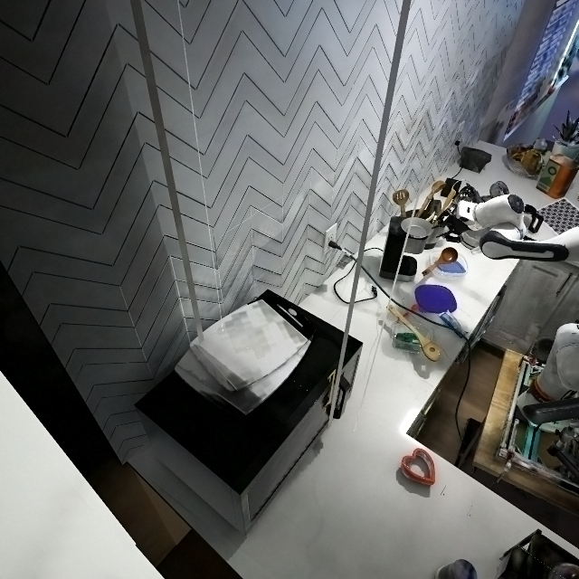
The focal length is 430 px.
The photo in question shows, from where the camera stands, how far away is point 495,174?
2.66 m

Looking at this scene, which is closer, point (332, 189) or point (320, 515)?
point (320, 515)

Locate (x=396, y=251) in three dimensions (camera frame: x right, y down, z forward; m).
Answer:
(0.459, -0.165, 1.846)

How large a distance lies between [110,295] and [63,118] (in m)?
0.40

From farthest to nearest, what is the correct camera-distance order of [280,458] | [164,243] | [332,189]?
[332,189], [280,458], [164,243]

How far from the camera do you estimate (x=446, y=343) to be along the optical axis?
1.71 metres

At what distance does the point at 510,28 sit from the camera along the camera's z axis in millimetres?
2395

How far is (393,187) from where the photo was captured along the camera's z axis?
209.0cm

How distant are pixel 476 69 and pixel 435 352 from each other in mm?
1600

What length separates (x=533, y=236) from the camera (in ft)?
7.28

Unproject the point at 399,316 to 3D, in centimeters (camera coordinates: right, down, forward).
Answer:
(43.5, 10.6, 170.4)

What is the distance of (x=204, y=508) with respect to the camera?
1.26 metres

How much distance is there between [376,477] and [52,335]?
1003 millimetres

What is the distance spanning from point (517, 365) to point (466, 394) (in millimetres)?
790

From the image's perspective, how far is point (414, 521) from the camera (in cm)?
124.4

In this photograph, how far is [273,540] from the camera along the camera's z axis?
1202 mm

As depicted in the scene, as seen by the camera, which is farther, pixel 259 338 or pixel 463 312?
pixel 463 312

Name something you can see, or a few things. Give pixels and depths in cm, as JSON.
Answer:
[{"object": "purple lid", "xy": [424, 293], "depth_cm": 190.2}, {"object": "wooden spatula", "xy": [436, 348], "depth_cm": 159.2}]
